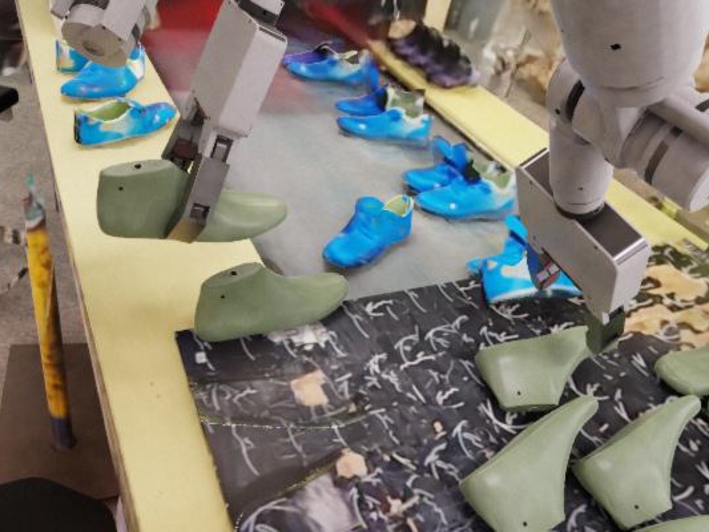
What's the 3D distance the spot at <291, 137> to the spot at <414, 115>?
38.2 cm
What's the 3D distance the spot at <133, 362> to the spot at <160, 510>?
21.7 cm
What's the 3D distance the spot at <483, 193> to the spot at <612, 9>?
109.9 cm
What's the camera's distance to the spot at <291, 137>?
150.2 cm
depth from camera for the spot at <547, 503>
66.6 cm
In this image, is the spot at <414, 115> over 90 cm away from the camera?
Yes
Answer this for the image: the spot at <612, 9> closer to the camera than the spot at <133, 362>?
Yes
